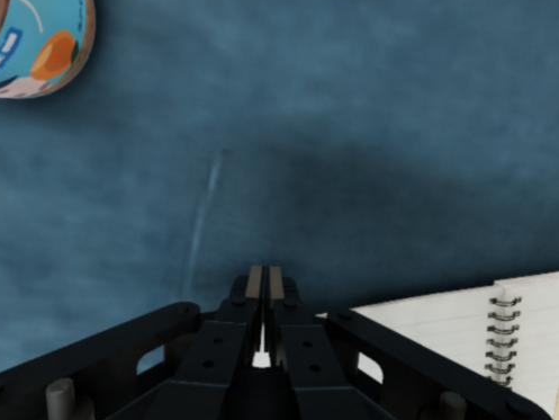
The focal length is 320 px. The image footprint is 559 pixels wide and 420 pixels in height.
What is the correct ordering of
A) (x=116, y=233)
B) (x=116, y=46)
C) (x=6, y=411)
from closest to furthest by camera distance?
1. (x=6, y=411)
2. (x=116, y=46)
3. (x=116, y=233)

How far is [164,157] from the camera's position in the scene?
0.490ft

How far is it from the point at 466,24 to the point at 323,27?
6.3cm

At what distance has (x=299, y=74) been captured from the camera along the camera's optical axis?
14.4cm

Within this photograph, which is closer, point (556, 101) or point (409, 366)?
point (409, 366)

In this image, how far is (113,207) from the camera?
0.505 feet

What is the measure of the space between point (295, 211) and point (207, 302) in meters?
0.07

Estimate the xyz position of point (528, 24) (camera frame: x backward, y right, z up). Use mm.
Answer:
(-144, 110, 82)

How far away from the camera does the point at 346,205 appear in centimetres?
16.1

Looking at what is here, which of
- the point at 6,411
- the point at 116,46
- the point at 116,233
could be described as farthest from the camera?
the point at 116,233

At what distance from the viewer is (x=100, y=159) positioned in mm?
148

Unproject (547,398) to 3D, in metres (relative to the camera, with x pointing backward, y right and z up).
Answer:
(-0.187, 0.157, -0.110)

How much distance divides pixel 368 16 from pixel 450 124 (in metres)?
0.06

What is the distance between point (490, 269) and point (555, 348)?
56mm

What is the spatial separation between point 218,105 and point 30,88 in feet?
0.23

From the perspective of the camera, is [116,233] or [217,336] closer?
[217,336]

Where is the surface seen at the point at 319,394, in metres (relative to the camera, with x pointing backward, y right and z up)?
(-0.060, 0.008, -0.035)

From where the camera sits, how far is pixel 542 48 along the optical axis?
147mm

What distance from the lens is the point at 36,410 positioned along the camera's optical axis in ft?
0.22

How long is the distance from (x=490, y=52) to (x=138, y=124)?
162mm

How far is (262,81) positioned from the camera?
0.471 feet

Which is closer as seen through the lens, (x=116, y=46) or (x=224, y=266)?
(x=116, y=46)

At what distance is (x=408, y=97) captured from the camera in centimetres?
14.9
